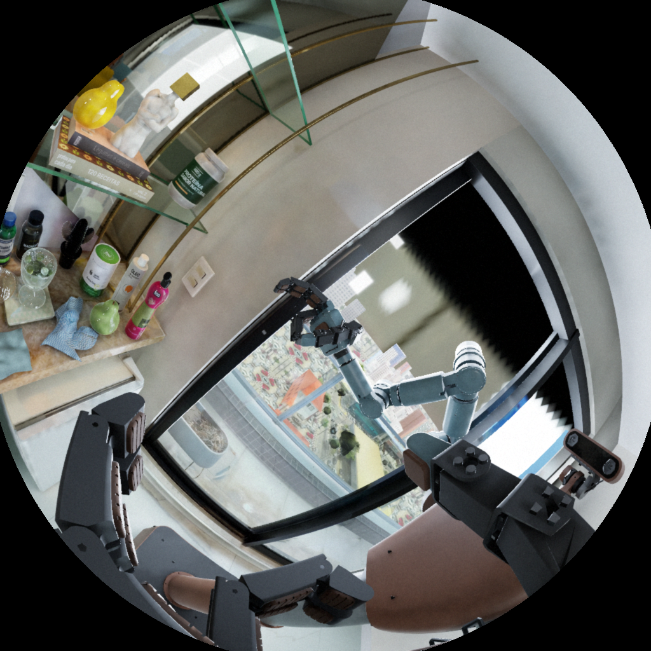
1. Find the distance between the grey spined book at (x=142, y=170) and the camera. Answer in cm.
about 31.7cm
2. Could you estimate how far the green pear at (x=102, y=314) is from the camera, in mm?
about 427mm
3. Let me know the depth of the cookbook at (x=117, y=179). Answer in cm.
about 25.9cm
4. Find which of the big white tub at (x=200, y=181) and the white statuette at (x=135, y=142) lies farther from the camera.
the big white tub
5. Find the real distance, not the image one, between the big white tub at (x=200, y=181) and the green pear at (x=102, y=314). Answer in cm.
about 47.5cm
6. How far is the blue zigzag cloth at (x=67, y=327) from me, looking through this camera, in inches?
about 13.0in
